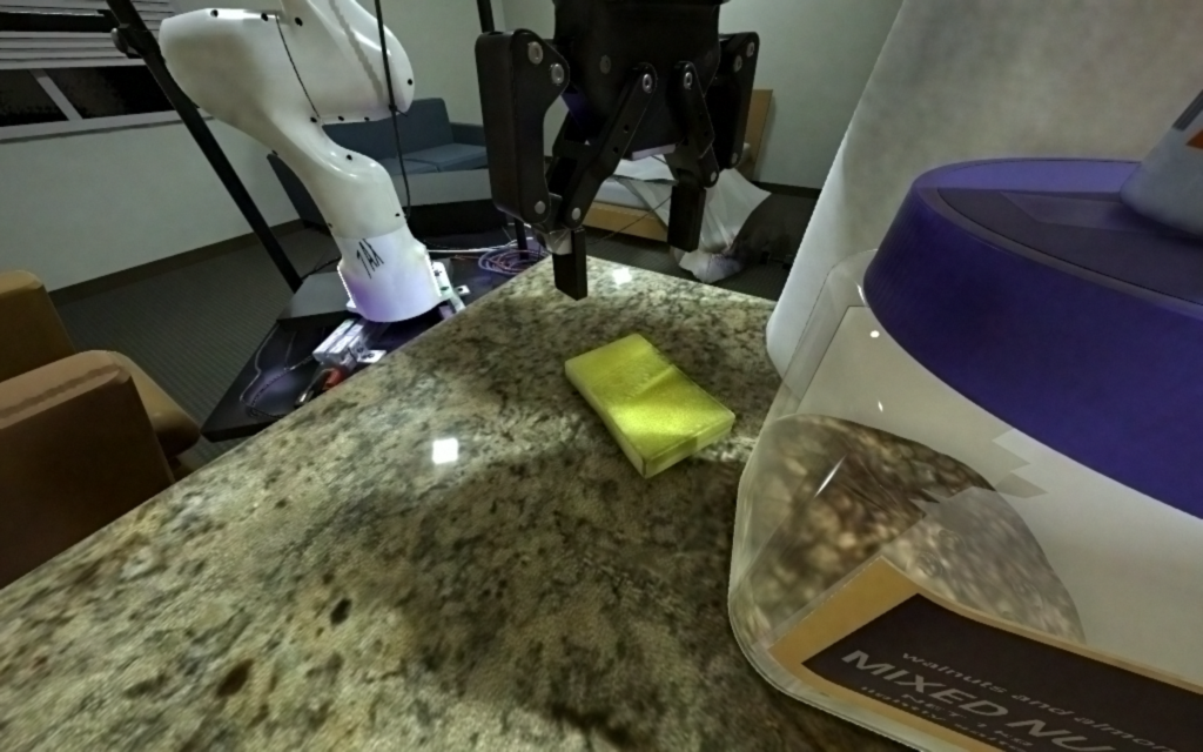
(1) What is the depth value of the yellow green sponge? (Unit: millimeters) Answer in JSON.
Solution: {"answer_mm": 259}
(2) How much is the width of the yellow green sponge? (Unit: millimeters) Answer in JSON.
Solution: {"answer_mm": 69}
